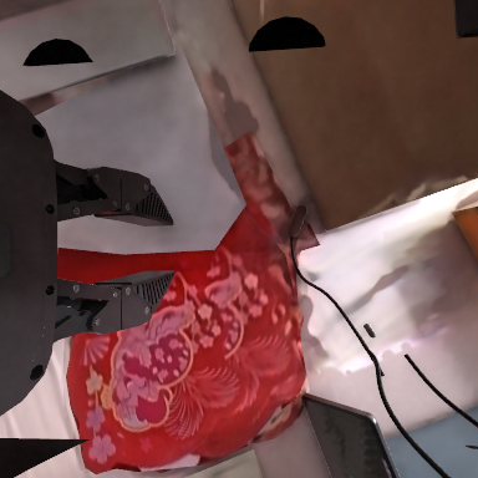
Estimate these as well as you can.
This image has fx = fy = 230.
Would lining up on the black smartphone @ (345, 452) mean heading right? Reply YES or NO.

YES

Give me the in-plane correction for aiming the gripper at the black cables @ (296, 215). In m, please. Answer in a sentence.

The planar move that aligns the end effector with the black cables @ (296, 215) is 0.127 m right and 0.033 m up.

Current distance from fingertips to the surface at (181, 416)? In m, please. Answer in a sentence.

The separation between the fingertips and the surface at (181, 416) measures 0.167 m.

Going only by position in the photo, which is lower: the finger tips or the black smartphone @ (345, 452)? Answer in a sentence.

In the photo, the black smartphone @ (345, 452) appears lower than the finger tips.

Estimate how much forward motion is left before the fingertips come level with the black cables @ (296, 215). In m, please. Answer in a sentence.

Moving straight along its axis, the tool tip reaches the level of the black cables @ (296, 215) after 0.042 m.

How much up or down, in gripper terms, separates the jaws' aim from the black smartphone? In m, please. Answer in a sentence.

Seen from the wrist camera, the black smartphone sits off the gripper axis vertically, at 0.175 m down.

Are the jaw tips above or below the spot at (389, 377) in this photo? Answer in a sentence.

The jaw tips appear above the spot at (389, 377) in the photo.

